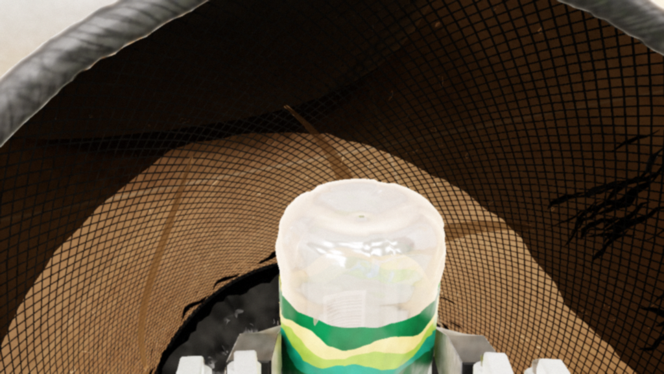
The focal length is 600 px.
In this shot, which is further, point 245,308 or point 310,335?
point 245,308

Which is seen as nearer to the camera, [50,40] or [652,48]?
[50,40]

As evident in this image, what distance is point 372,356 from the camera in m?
0.183

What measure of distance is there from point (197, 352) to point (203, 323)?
0.65 inches

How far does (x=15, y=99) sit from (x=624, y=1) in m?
0.138

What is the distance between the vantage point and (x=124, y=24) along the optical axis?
0.415 ft

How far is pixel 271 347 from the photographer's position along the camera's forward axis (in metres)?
0.179

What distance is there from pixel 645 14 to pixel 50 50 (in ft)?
0.446

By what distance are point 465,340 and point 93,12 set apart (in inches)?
5.50

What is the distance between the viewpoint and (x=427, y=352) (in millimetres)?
199

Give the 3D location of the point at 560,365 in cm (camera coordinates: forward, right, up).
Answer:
(14.3, 5.5, -4.3)

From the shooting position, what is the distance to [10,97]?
0.388ft

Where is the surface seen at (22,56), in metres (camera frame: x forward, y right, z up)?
(0.341, -0.176, 0.074)

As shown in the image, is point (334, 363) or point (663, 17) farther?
point (334, 363)

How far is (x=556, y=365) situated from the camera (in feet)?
0.471

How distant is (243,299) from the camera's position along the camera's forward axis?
0.341 metres

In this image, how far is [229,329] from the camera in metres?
0.341
